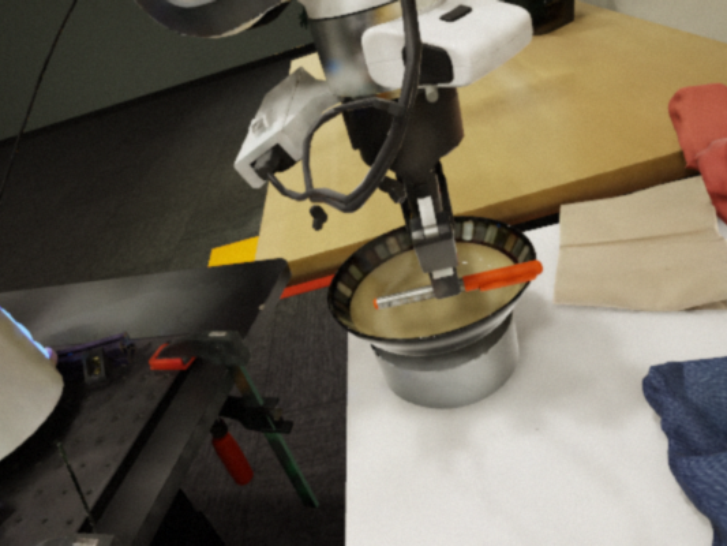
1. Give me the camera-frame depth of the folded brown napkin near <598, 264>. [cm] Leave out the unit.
64.4
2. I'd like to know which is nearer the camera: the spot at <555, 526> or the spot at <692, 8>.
spot at <555, 526>
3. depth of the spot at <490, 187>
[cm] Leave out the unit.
81.9
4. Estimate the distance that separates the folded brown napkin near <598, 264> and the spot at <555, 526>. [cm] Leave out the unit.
32.2
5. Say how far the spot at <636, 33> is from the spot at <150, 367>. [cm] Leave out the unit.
118.1
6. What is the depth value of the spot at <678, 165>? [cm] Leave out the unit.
76.8
